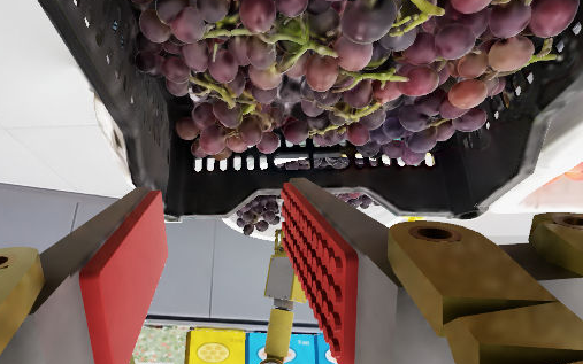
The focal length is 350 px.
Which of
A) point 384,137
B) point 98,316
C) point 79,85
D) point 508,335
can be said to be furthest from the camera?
point 79,85

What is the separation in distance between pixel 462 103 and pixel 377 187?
0.151 m

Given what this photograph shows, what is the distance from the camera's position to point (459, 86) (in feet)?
1.047

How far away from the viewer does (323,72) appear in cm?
28.6

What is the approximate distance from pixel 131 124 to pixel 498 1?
0.294 m

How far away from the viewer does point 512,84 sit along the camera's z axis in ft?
1.211

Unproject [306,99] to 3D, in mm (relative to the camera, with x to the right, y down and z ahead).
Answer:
(11, -83, 372)

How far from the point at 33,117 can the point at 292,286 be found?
1499 mm

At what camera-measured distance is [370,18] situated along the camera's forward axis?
0.772 feet

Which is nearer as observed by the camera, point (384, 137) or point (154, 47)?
point (154, 47)

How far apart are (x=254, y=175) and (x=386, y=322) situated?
406 mm

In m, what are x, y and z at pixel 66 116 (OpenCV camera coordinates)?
(-1.029, -0.297, 1.492)

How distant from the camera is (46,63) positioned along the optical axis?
1229 mm

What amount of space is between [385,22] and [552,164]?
0.278m

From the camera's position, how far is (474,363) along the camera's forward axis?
27mm

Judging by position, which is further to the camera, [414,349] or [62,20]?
[62,20]

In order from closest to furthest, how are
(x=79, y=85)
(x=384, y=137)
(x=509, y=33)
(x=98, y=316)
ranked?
1. (x=98, y=316)
2. (x=509, y=33)
3. (x=384, y=137)
4. (x=79, y=85)

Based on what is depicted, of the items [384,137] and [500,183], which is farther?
[384,137]

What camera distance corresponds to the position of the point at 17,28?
3.582 ft

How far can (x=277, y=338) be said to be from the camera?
0.682 m

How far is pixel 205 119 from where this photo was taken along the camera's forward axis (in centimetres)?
38.2

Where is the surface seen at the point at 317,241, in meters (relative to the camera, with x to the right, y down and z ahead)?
(0.004, 0.011, 0.067)

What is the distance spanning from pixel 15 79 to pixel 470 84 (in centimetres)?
160.0
